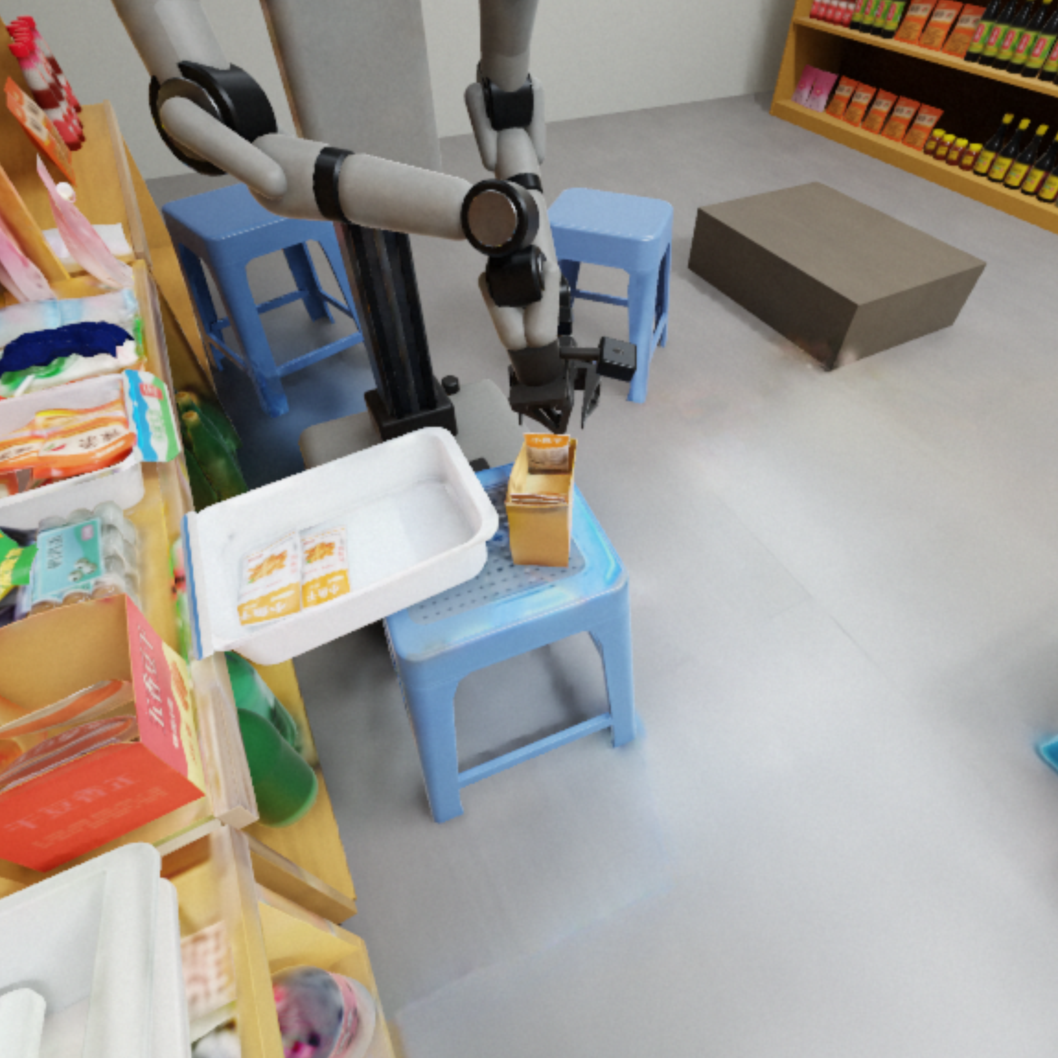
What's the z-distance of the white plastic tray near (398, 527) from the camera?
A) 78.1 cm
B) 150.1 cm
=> A
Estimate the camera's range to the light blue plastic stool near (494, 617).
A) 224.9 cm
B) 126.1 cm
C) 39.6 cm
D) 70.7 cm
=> D
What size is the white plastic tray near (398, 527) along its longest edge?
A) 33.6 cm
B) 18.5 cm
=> A
